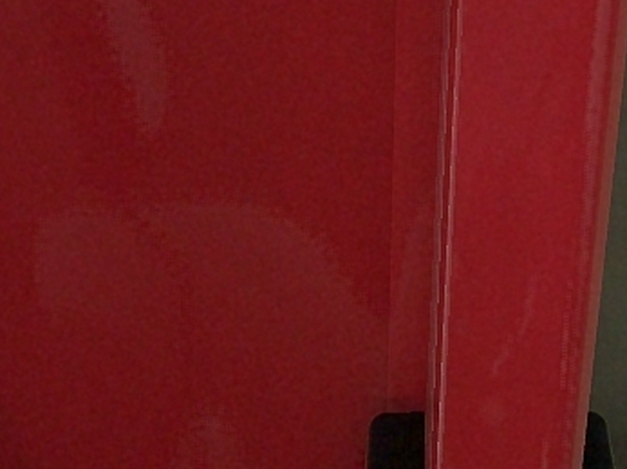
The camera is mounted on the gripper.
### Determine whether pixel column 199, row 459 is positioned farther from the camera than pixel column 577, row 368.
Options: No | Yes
Yes

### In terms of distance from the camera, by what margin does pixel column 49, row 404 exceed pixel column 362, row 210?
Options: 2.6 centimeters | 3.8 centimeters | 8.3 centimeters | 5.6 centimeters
3.8 centimeters

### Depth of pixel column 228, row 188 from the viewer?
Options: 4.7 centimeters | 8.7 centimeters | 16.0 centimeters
16.0 centimeters

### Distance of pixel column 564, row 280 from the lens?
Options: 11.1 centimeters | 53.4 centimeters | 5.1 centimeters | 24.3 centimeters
11.1 centimeters

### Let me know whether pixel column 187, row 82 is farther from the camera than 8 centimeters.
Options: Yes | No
Yes

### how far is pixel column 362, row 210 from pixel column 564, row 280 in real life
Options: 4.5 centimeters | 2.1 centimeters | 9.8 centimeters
4.5 centimeters

